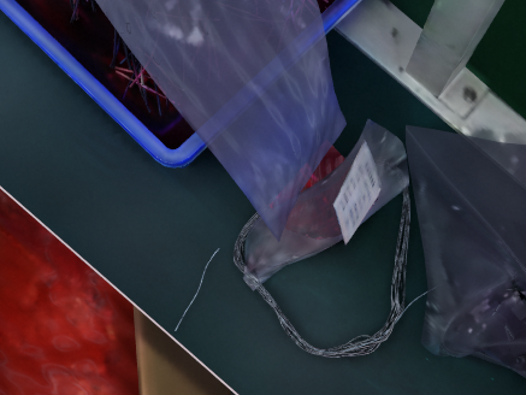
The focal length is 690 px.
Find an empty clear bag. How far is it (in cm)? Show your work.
Location: (218, 59)
Edge pixels: (180, 113), (321, 14)
Size in the image = √((321 − 180)² + (113 − 14)²) = 172 px
Actual size ≈ 12.7 cm
Depth = focal length × actual size / size in the image = 690 × 12.7 / 172 = 50.9 cm
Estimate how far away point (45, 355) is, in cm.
116.5
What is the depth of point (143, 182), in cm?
57.5
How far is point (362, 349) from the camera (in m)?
0.569
